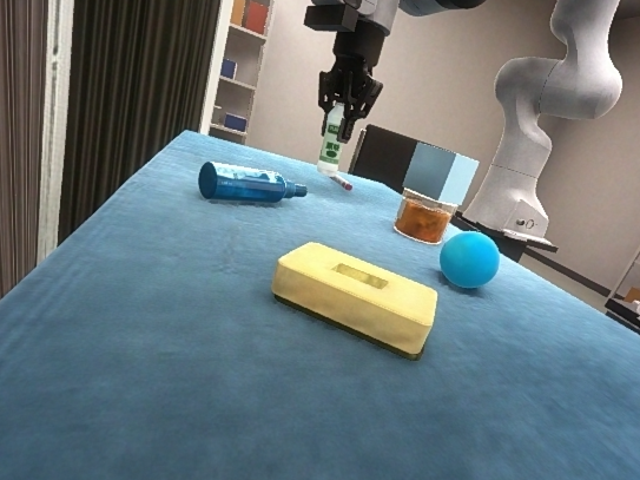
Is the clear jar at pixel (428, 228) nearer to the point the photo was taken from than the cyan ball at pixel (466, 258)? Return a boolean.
false
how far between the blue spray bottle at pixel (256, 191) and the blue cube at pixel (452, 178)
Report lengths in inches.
10.8 inches
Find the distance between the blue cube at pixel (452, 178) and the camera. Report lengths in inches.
20.0 inches
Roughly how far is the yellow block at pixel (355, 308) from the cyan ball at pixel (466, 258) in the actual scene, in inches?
7.4 inches
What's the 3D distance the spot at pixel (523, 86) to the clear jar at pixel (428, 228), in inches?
20.1 inches
